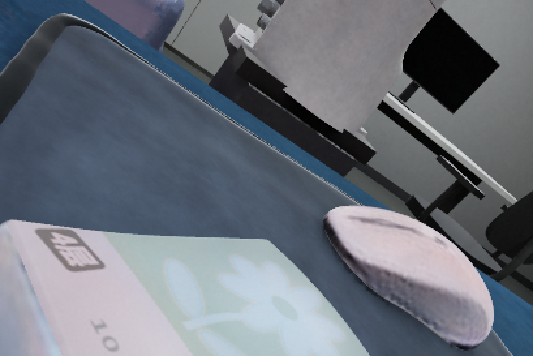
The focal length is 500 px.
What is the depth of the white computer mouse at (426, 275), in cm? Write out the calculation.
Physical span ≈ 9.0 cm
Edges: (331, 210), (492, 321)
Span in the image = sqrt((492 - 331)^2 + (321 - 210)^2) = 196 px
Depth = focal length * physical span / span in the image = 500 * 9.0 / 196 = 23.0 cm
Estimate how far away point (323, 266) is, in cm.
20.6
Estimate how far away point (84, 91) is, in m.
0.186
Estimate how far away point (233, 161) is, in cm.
23.4
